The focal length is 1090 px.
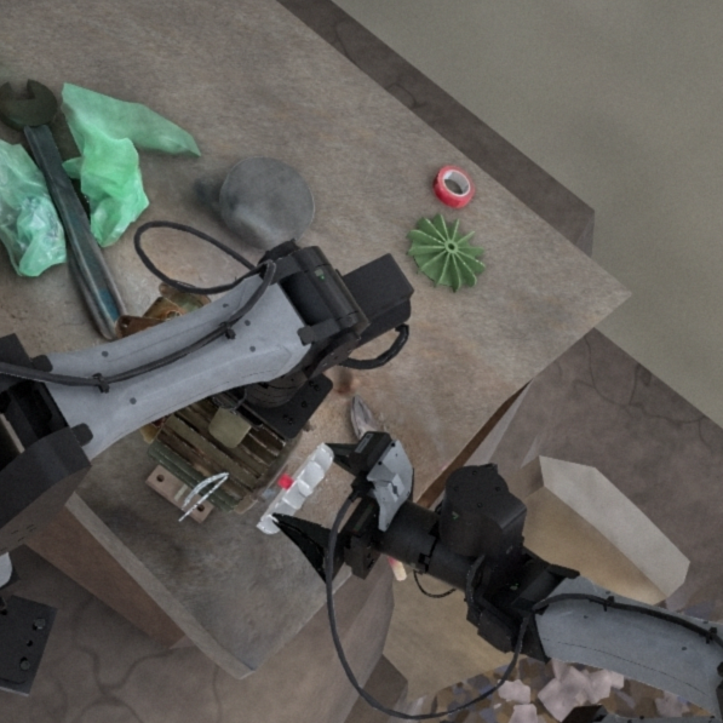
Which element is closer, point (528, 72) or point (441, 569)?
point (441, 569)

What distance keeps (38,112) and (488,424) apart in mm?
656

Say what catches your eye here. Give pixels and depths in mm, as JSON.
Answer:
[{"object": "green plastic bag", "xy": [116, 135], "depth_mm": 1256}, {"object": "white impeller", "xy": [307, 470], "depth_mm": 1069}, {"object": "red tape roll", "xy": [442, 196], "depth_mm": 1440}, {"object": "green impeller", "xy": [431, 240], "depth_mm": 1389}, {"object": "wrench", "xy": [80, 237], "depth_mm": 1197}]

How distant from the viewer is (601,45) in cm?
223.6

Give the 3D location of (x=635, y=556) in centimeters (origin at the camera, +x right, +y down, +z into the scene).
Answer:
(39.2, 27.9, 156.2)

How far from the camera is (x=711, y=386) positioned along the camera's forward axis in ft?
9.07

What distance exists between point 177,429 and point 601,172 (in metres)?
1.67

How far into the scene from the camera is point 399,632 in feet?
6.86

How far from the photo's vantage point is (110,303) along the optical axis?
117.6 centimetres

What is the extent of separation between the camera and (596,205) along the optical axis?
2536 mm

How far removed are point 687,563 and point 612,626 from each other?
0.76m

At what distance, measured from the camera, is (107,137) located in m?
1.19

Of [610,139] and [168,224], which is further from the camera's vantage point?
[610,139]

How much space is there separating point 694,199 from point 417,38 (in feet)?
2.37

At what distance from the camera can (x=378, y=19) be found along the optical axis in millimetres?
2467

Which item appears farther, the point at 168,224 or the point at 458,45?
the point at 458,45

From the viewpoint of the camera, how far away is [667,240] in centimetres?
250.6

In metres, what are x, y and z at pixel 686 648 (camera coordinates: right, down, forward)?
(0.250, 0.221, 0.845)
